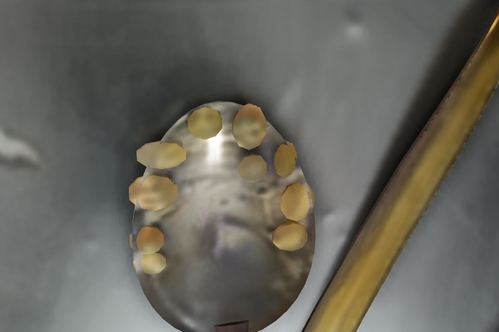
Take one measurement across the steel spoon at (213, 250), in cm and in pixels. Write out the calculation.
Physical size ≈ 4.7 cm
Edges: (133, 252), (314, 249)
Apparent size = √((314 − 133)² + (252 − 249)²) = 181 px
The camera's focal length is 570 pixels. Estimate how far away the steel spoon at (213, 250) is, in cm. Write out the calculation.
Depth = focal length × physical size ÷ apparent size = 570 × 4.7 ÷ 181 = 14.8 cm
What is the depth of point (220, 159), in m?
0.144
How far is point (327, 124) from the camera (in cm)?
15.0
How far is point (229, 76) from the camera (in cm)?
14.0
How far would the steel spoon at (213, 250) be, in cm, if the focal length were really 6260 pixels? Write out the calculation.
Depth = focal length × physical size ÷ apparent size = 6260 × 4.7 ÷ 181 = 162.6 cm
